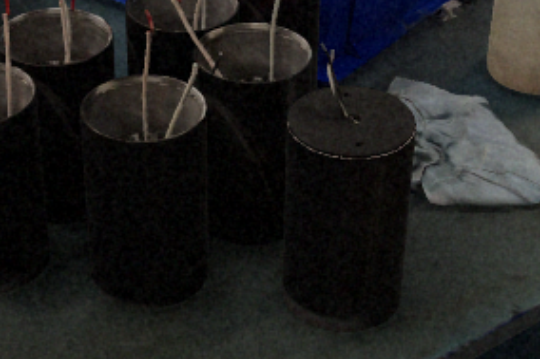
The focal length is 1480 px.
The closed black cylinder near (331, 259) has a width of 93 millimetres.
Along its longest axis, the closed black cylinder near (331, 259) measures 190 millimetres.
